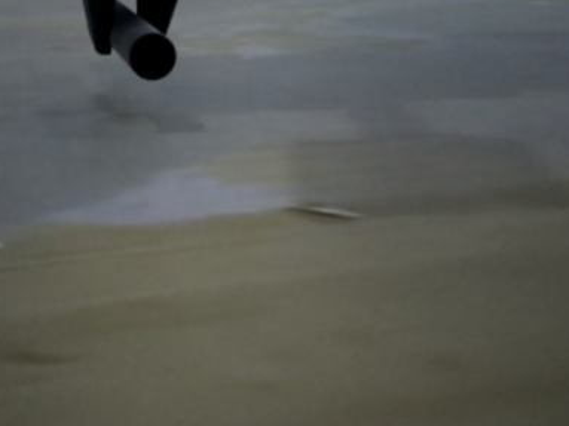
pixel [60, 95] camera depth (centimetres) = 24.1
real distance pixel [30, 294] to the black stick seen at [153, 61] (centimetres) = 8.5
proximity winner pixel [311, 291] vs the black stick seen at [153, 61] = pixel [311, 291]
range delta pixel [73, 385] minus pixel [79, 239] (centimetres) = -4.2
